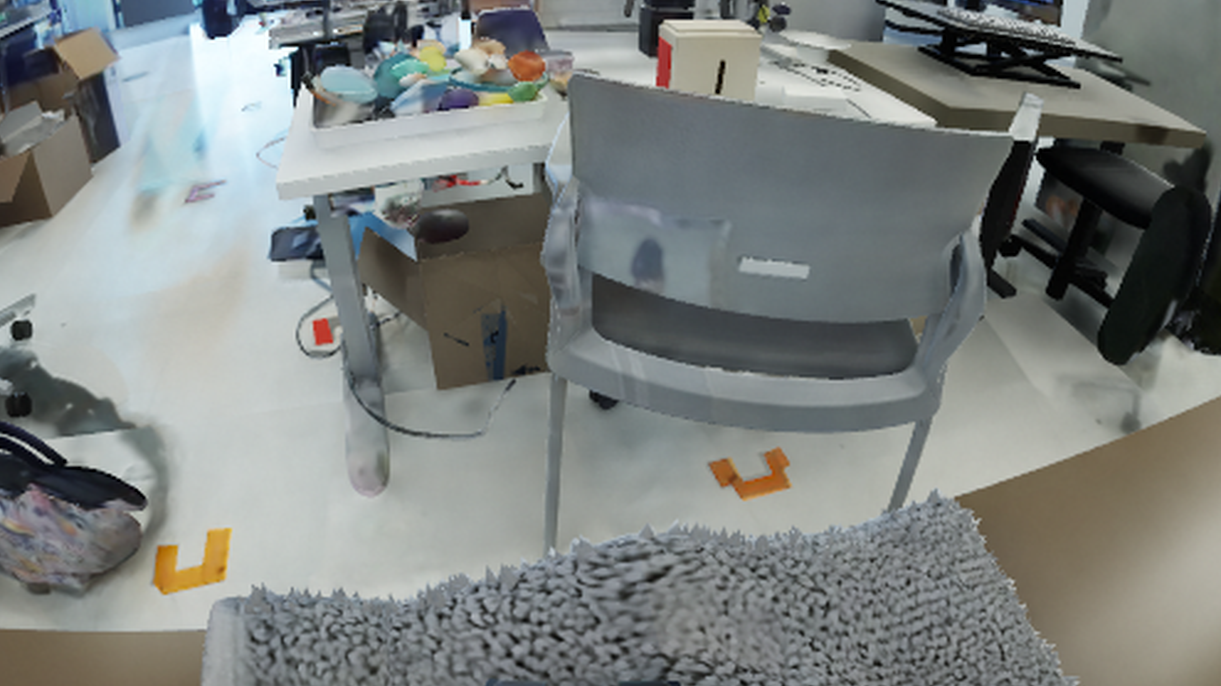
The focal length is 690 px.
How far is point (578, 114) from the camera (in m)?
0.67
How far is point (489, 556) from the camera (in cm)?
110.9
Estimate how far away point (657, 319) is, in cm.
87.8
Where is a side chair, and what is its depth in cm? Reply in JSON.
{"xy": [802, 260], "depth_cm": 70.2}
